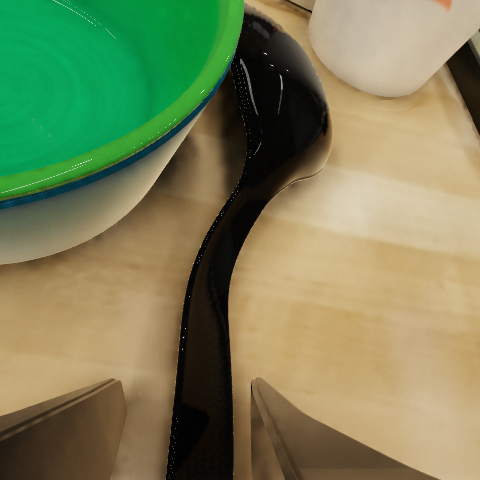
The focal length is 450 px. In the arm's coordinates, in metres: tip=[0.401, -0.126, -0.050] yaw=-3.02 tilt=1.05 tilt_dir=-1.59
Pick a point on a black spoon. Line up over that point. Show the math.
Black spoon: pixel (271, 122)
Where the gripper would land: (182, 398)
Gap right in the image ≈ 0.016 m
Gap up in the image ≈ 0.065 m
Image right, in the arm's axes = (cos(yaw), sin(yaw)) = (cos(-3.02), sin(-3.02)) = (-0.993, -0.121)
Image up, in the arm's axes = (-sin(yaw), cos(yaw)) = (0.121, -0.993)
Move = gap right · image right + gap up · image up = 0.016 · (-0.993, -0.121) + 0.065 · (0.121, -0.993) = (-0.008, -0.066) m
New position = tip + move = (0.401, -0.126) + (-0.008, -0.066) = (0.393, -0.192) m
Length of the move = √((-0.008)² + (-0.066)²) = 0.066 m
Already lined up (within 0.02 m)? 0.066 ≥ 0.02, so no
